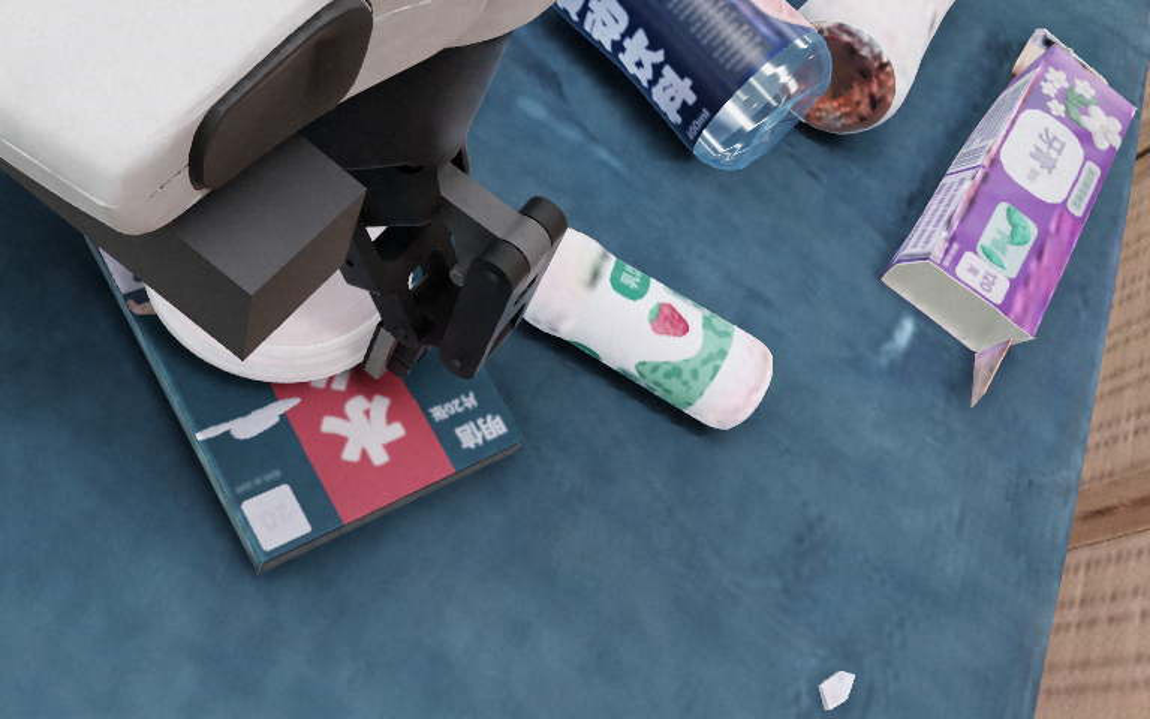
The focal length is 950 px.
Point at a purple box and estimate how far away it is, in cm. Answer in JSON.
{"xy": [1001, 184], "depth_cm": 44.5}
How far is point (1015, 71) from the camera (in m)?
0.534
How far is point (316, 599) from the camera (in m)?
0.300
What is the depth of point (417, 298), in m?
0.266
